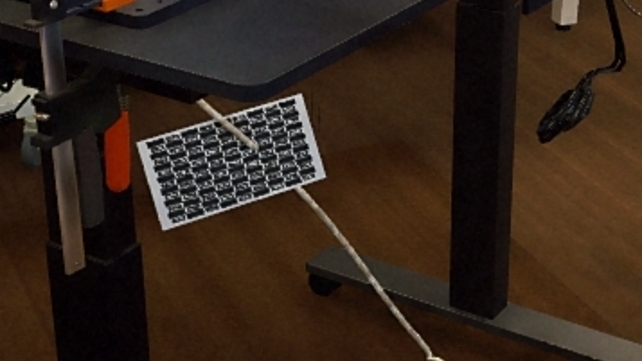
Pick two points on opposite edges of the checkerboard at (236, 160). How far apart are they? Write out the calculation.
True size ~ 22.6 cm
Edges: (149, 186), (314, 137)
Size in the image = sqrt((314 - 149)**2 + (186 - 137)**2) = 172 px
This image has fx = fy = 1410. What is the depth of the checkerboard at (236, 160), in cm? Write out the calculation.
Distance = focal length * true size / size in the image = 1410 * 22.6 / 172 = 185.3 cm
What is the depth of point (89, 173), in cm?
118.8
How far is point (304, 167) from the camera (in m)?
1.880
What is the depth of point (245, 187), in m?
1.845
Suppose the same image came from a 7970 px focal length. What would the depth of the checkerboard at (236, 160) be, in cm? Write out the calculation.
Distance = focal length * true size / size in the image = 7970 * 22.6 / 172 = 1047.2 cm
